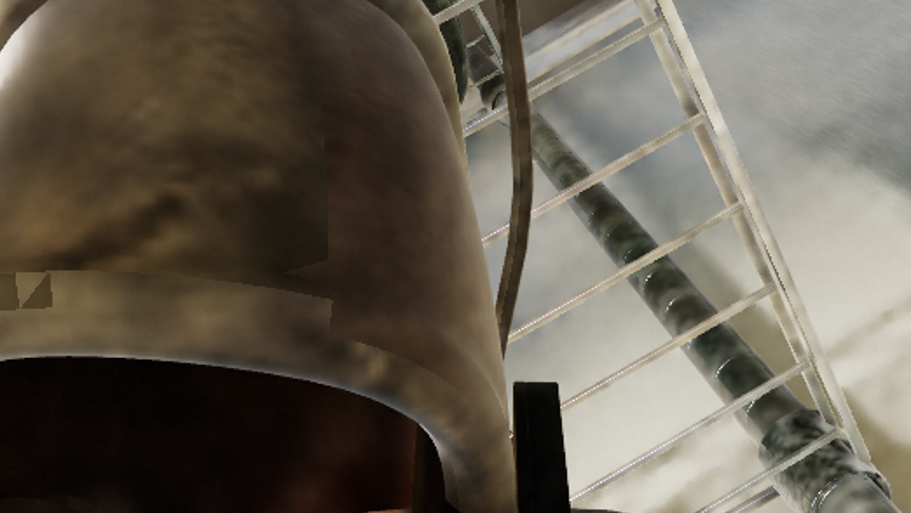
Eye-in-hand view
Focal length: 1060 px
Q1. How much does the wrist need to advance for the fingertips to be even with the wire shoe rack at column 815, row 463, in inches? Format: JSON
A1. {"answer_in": 5.8}

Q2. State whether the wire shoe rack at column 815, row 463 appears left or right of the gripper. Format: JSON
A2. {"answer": "right"}

